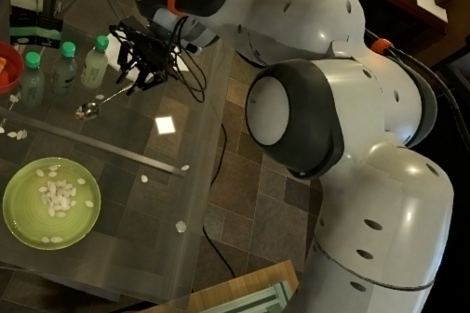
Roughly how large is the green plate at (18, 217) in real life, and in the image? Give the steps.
Physical size ~ 18.6 cm
Edge pixels: (2, 203), (100, 203)
Size in pixels = 100 - 2 = 98 px
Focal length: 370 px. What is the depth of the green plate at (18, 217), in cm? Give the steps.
Depth = focal length * physical size / size in pixels = 370 * 18.6 / 98 = 70.2 cm
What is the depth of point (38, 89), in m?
0.757
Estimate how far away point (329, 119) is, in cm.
32.3
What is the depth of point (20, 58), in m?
0.816
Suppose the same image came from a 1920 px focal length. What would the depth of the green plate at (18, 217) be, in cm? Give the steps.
Depth = focal length * physical size / size in pixels = 1920 * 18.6 / 98 = 364.4 cm
